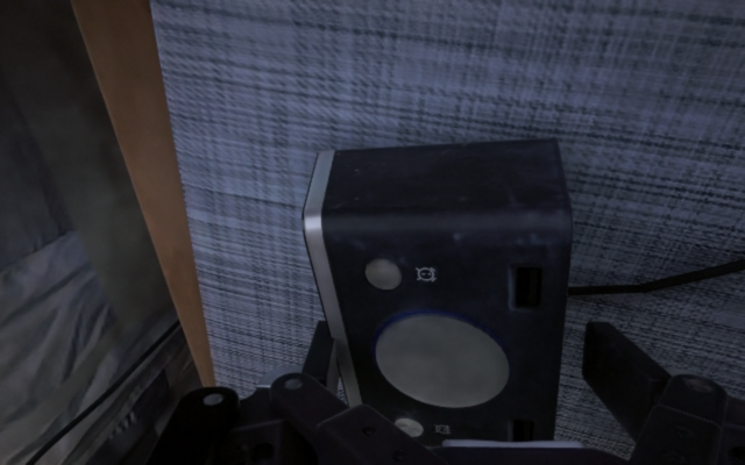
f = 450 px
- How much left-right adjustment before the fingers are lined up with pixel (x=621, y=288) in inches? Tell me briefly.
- I'd say 2.5 inches right.
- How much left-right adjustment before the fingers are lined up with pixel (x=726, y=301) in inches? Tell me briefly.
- I'd say 4.2 inches right.
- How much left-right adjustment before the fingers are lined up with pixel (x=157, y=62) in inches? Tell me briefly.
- I'd say 4.7 inches left.
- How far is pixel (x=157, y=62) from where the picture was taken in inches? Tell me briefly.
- 7.1 inches or so.
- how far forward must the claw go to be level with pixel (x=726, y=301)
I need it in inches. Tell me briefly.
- Around 0.3 inches forward.
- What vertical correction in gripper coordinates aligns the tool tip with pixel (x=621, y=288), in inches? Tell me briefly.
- Move the gripper 0.6 inches up.
